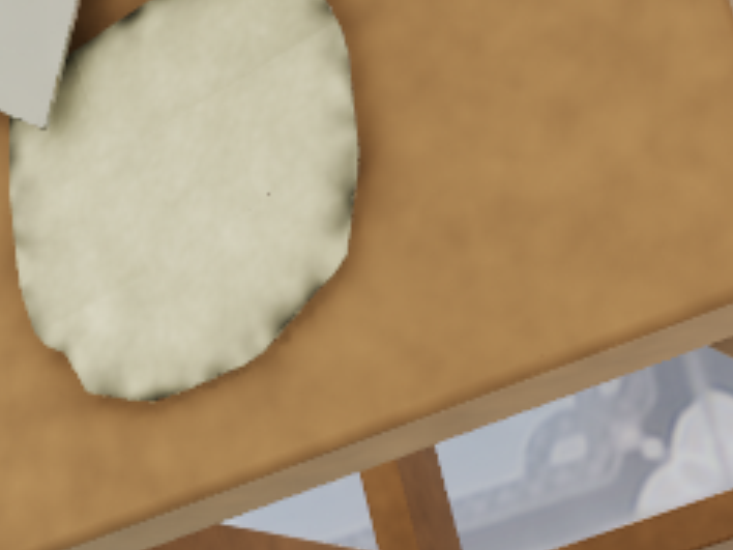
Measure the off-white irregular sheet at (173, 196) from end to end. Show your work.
Actual span ≈ 10.9 cm
Edge pixels: (21, 294), (350, 83)
Span in pixels = √((350 - 21)² + (294 - 83)²) = 391 px
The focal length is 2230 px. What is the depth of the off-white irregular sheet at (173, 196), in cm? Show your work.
Distance from the camera = focal length × actual span / span in pixels = 2230 × 10.9 / 391 = 62.2 cm
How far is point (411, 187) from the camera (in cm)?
55.6
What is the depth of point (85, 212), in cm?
59.9
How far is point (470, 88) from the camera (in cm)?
55.6
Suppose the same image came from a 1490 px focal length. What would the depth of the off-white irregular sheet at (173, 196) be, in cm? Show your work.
Distance from the camera = focal length × actual span / span in pixels = 1490 × 10.9 / 391 = 41.5 cm
